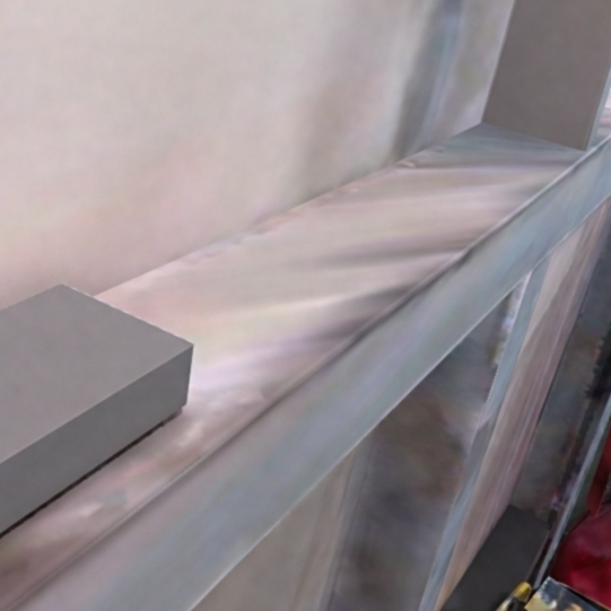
Query: How much farther than the grey rectangular box near (72, 371) is the spot at (485, 169) from the camera?
Result: 21.8 centimetres farther.
Query: camera to the spot at (320, 337) longer than camera to the spot at (512, 551)? Reply YES or NO.
Result: NO.
Query: Give the depth of the spot at (574, 211) relative to the camera.
Result: The camera is 44.2 centimetres from the spot at (574, 211).
Query: Which is nearer to the camera, would you say: the spot at (552, 384) or the spot at (464, 372)?
Result: The spot at (464, 372), it seems.
Query: Tell me the distance from the viewpoint to the spot at (229, 403).
Result: The spot at (229, 403) sits about 18.5 centimetres away.
